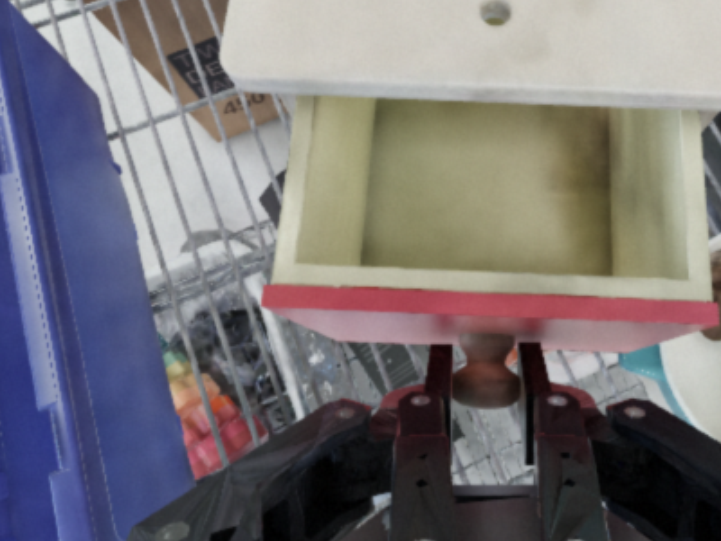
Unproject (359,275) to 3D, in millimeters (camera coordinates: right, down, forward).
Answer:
(1, 1, 157)

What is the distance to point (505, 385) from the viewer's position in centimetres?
17.6

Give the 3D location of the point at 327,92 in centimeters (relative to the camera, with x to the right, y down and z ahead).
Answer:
(-0.8, -4.9, 16.6)

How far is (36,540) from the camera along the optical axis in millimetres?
371

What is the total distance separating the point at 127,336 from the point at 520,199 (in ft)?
0.696

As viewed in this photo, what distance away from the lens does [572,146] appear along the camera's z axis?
0.789 ft

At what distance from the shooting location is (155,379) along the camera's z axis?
35.5 cm

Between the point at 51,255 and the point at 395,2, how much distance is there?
0.180 meters

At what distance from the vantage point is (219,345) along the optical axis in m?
0.877

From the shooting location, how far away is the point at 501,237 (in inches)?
9.36

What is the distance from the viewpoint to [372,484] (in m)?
0.154

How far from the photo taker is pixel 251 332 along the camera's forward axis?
85.6 cm

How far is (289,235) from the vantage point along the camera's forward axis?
0.163m

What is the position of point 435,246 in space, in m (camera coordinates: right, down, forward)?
(0.032, -0.010, 0.242)
